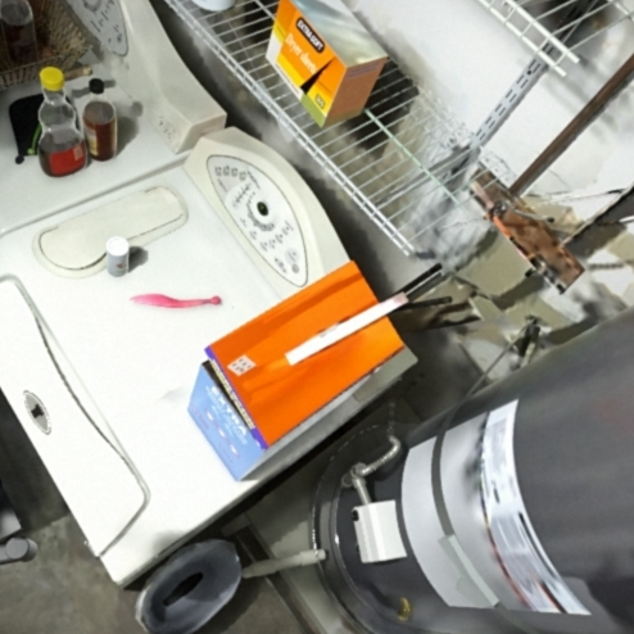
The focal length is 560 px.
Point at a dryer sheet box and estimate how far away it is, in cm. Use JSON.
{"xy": [308, 30], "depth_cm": 90.6}
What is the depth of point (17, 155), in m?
1.191
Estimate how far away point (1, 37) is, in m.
1.309
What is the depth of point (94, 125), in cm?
113.1
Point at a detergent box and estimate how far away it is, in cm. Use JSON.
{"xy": [335, 316], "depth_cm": 86.1}
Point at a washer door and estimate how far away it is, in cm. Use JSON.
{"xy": [57, 433], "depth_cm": 102.1}
